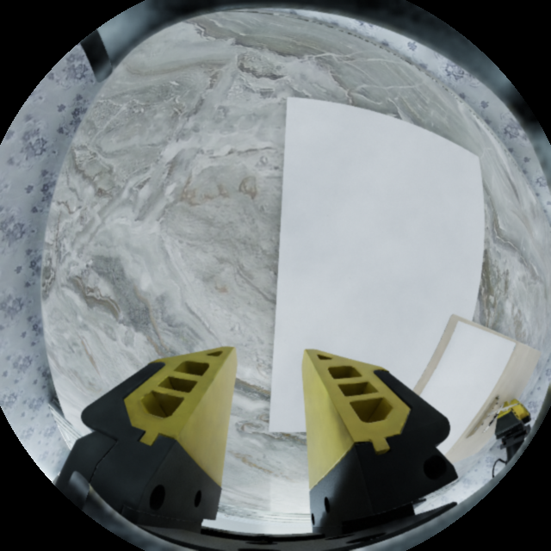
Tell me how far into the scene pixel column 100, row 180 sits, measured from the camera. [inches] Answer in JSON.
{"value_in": 5.2}
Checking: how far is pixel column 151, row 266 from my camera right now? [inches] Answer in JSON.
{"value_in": 5.7}
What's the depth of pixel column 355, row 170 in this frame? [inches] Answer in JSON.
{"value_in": 5.2}
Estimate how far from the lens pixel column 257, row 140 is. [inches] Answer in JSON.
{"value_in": 5.1}
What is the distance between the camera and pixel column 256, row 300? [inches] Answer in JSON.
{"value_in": 5.8}
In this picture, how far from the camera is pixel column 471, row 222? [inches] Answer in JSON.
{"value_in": 5.3}
